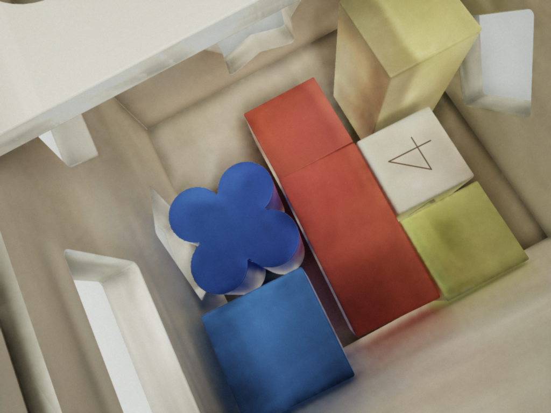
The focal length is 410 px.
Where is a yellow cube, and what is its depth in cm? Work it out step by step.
Pixel: (475, 233)
Edge pixels: (440, 200), (483, 282)
Size in pixels = sqrt((483 - 440)^2 + (282 - 200)^2) = 93 px
Physical size: about 2.9 cm
Distance = focal length * physical size / size in pixels = 410 * 2.9 / 93 = 12.8 cm
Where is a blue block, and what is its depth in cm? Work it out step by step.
Pixel: (294, 363)
Edge pixels: (248, 292), (302, 401)
Size in pixels = sqrt((302 - 248)^2 + (401 - 292)^2) = 122 px
Physical size: about 2.9 cm
Distance = focal length * physical size / size in pixels = 410 * 2.9 / 122 = 9.7 cm
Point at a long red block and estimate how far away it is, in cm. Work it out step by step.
Pixel: (358, 215)
Edge pixels: (319, 159), (397, 318)
Size in pixels = sqrt((397 - 319)^2 + (318 - 159)^2) = 177 px
Physical size: about 5.8 cm
Distance = focal length * physical size / size in pixels = 410 * 5.8 / 177 = 13.4 cm
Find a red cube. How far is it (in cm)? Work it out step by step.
Pixel: (296, 139)
Edge pixels: (262, 154), (336, 114)
Size in pixels = sqrt((336 - 262)^2 + (154 - 114)^2) = 84 px
Physical size: about 3.0 cm
Distance = focal length * physical size / size in pixels = 410 * 3.0 / 84 = 14.6 cm
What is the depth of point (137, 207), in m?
0.115
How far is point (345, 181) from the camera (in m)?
0.138
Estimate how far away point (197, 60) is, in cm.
15.8
